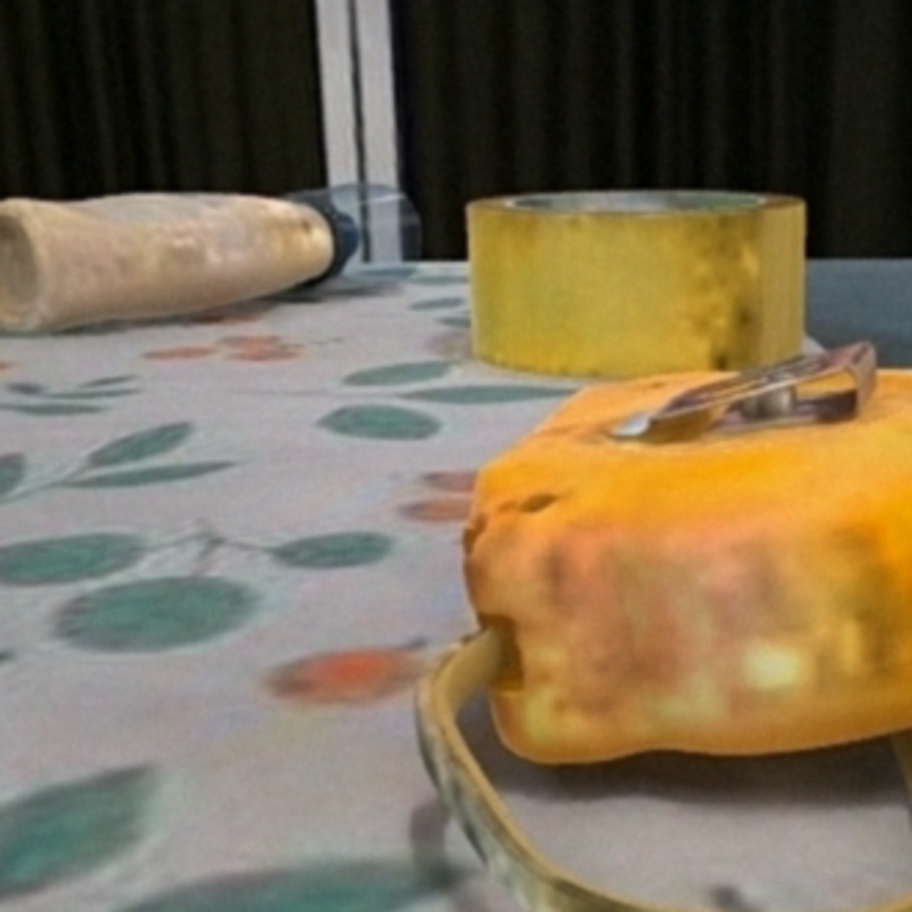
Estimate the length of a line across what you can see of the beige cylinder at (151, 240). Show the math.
Physical size ~ 4.4 cm
Opposite edges: (150, 192), (155, 316)
Size in the image = sqrt((155 - 150)**2 + (316 - 192)**2) = 124 px
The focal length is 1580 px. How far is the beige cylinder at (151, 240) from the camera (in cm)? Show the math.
Depth = focal length * physical size / size in the image = 1580 * 4.4 / 124 = 56.1 cm
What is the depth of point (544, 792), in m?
0.18
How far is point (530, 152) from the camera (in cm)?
103.3
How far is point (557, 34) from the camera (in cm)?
100.5
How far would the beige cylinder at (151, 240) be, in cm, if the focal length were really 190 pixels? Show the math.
Depth = focal length * physical size / size in the image = 190 * 4.4 / 124 = 6.7 cm
